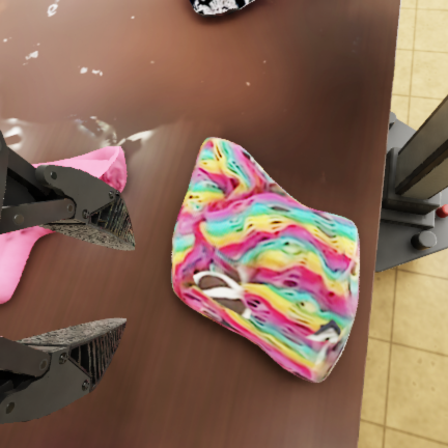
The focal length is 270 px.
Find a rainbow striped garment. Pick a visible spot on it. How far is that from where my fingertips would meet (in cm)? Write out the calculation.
Where the fingertips would meet: pixel (125, 283), depth ~ 19.2 cm
Rainbow striped garment: pixel (236, 233), depth ~ 29.7 cm
Ahead = object depth - fingertip depth = 29.7 - 19.2 = 10.5 cm
Right of the fingertips ~ 7.7 cm
Down from the fingertips ~ -3.1 cm
Total distance = sqrt(ahead**2 + right**2 + down**2) = sqrt(10.5**2 + 7.7**2 + (-3.1)**2) = 13.4 cm
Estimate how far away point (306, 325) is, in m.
0.272
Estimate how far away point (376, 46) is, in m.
0.417
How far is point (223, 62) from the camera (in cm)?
44.0
